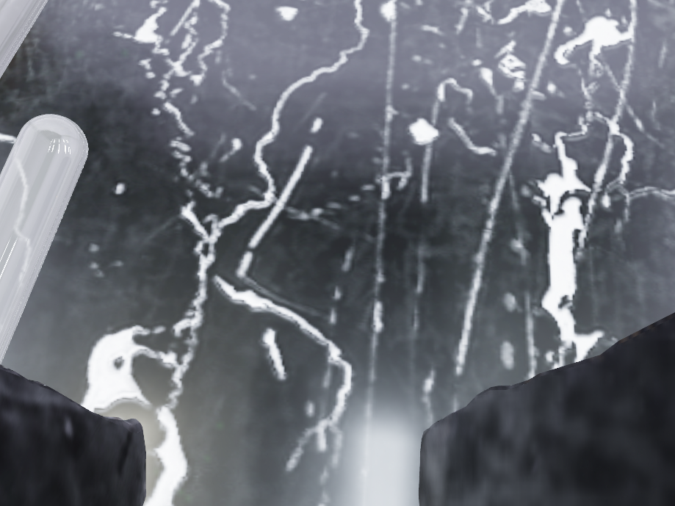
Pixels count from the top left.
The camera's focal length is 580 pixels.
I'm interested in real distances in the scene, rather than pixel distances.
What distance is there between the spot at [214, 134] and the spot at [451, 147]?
5.9 cm.

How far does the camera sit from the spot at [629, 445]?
3.0 cm.

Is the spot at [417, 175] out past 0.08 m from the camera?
Yes.

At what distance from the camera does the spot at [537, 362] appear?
13.1 cm.

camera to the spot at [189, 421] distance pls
12.5 cm.

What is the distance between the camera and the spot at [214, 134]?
14.4 cm.

